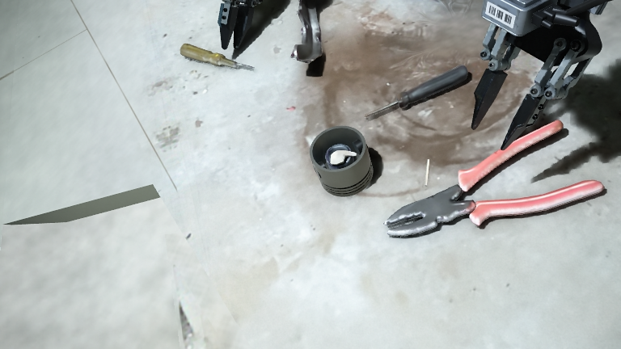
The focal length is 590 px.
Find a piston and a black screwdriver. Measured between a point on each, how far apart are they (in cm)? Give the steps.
Piston: at (363, 168), depth ≈ 62.3 cm
Black screwdriver: at (424, 91), depth ≈ 68.4 cm
Offset across the image ≈ 11.8 cm
Depth offset = 68.4 − 62.3 = 6.1 cm
Straight-line distance = √(offset across the image² + depth offset²) = √(11.8² + 6.1²) = 13.3 cm
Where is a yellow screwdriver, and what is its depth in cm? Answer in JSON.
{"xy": [194, 53], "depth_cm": 82.8}
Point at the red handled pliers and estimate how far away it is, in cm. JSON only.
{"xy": [435, 213], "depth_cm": 59.3}
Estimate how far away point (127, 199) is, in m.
0.75
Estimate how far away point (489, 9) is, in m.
0.46
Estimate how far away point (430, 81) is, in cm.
68.5
